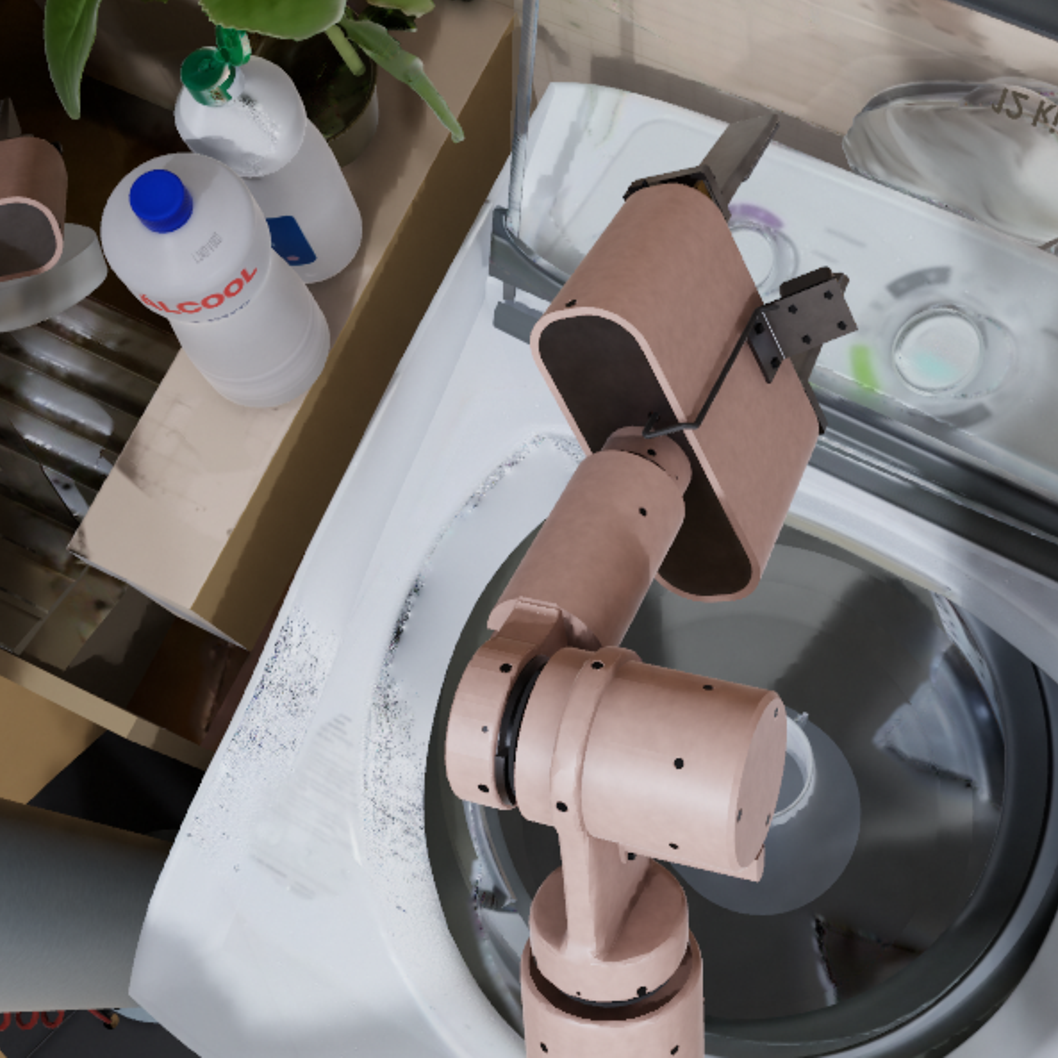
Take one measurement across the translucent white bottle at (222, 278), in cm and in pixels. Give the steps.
Real span: about 7.4 cm
Edges: (164, 317), (271, 246)
Span in the image = sqrt((271 - 164)^2 + (317 - 246)^2) = 128 px
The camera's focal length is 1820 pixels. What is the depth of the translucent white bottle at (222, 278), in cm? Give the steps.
Depth = focal length * real span / span in the image = 1820 * 7.4 / 128 = 105.2 cm
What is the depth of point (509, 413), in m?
1.242
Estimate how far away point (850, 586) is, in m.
1.726
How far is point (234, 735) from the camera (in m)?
1.169
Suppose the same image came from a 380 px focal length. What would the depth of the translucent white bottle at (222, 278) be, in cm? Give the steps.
Depth = focal length * real span / span in the image = 380 * 7.4 / 128 = 22.0 cm
